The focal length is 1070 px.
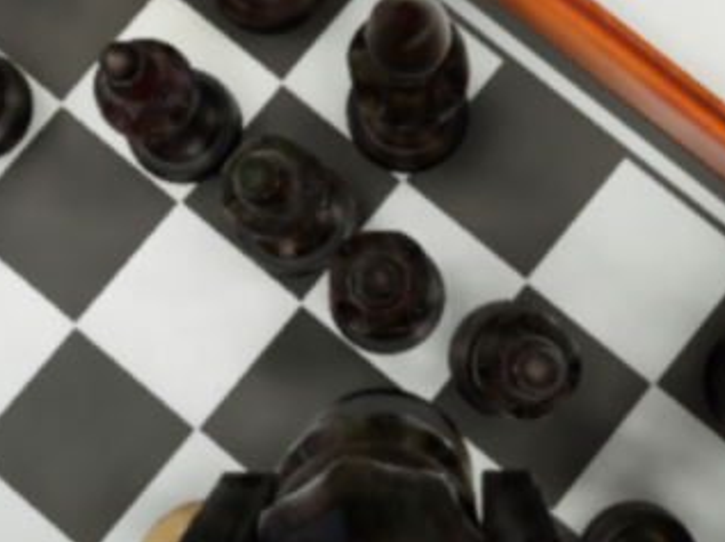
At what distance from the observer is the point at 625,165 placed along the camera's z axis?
0.857 feet

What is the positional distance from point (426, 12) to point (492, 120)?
0.287 feet

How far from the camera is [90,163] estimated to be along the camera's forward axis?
0.265 m

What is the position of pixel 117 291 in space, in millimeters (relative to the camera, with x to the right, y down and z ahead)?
(-60, 5, 263)

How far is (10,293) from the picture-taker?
264mm

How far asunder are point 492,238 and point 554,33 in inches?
2.13

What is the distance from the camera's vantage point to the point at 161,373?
26.1 cm

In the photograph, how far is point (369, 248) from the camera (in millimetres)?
211

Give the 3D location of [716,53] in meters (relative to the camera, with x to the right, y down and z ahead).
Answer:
(0.095, -0.058, 0.281)

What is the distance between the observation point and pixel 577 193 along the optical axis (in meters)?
0.261

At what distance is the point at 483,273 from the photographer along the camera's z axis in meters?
0.260

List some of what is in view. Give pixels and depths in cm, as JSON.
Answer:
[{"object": "black pawn", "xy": [280, 206], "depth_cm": 21.0}]

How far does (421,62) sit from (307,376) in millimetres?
98

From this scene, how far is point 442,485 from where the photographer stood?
115mm
